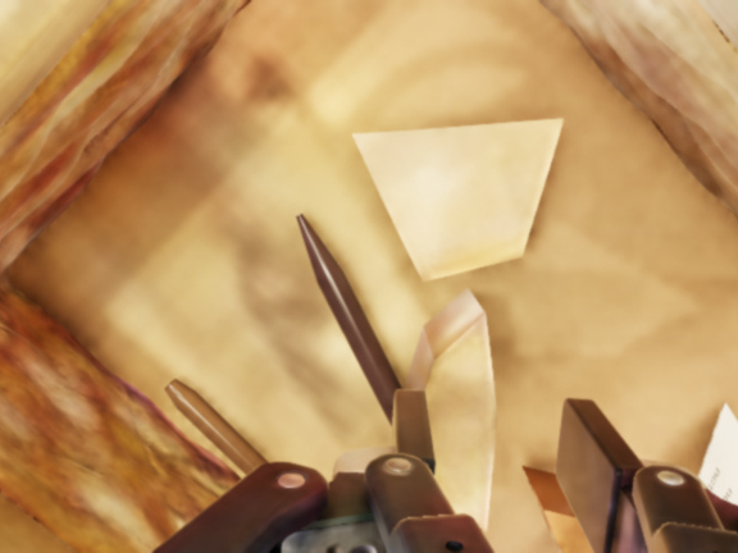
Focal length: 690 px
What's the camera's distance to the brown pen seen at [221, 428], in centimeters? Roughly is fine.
21 cm
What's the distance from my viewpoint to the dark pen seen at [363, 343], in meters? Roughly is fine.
0.20 m
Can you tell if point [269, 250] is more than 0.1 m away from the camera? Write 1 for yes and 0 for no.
1
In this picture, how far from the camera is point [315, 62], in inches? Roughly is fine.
8 in
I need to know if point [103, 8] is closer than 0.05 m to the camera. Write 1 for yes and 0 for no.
0
